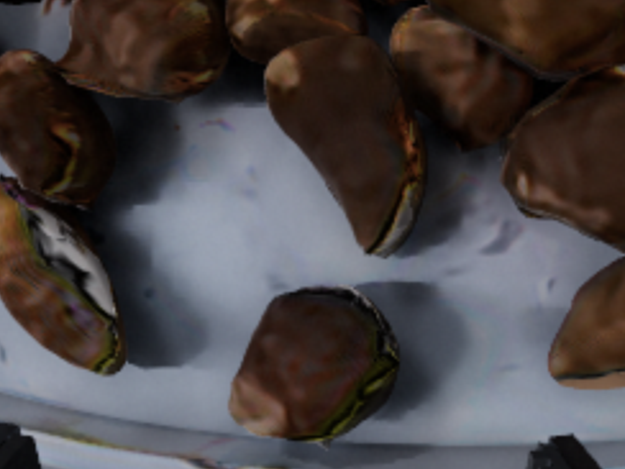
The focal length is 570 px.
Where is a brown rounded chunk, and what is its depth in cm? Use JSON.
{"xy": [339, 331], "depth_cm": 15.5}
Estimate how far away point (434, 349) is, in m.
0.186
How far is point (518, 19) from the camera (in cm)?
13.5
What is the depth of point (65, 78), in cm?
15.8
